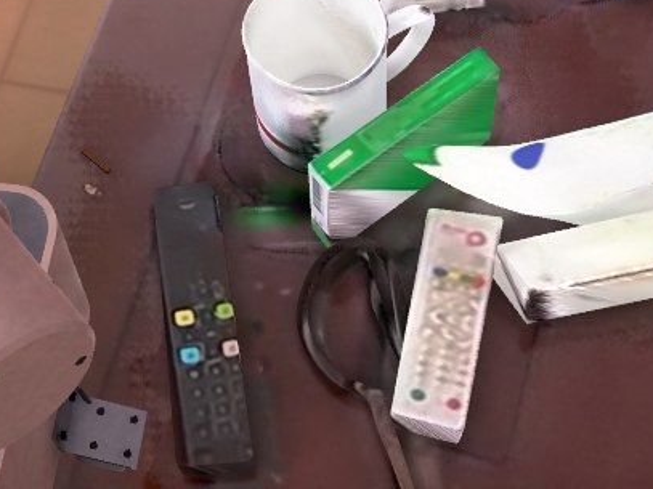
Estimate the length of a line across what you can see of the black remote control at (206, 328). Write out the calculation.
Real size ≈ 4.0 cm
Edge pixels: (165, 334), (235, 324)
Apparent size = sqrt((235 - 165)^2 + (334 - 324)^2) = 71 px
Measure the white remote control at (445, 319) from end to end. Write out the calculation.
Real size ≈ 13.3 cm
Edge pixels: (424, 436), (465, 213)
Apparent size = sqrt((465 - 424)^2 + (436 - 213)^2) = 227 px
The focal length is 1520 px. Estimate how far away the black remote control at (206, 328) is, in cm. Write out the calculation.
Depth = focal length * real size / apparent size = 1520 * 4.0 / 71 = 85.6 cm
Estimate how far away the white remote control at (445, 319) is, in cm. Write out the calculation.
Depth = focal length * real size / apparent size = 1520 * 13.3 / 227 = 89.1 cm
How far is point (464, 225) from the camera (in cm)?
87.5
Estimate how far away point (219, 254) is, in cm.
88.2
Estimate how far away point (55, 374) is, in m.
0.47
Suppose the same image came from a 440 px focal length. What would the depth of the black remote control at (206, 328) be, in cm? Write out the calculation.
Depth = focal length * real size / apparent size = 440 * 4.0 / 71 = 24.8 cm
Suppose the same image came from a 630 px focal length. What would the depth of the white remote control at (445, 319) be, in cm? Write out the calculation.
Depth = focal length * real size / apparent size = 630 * 13.3 / 227 = 36.9 cm
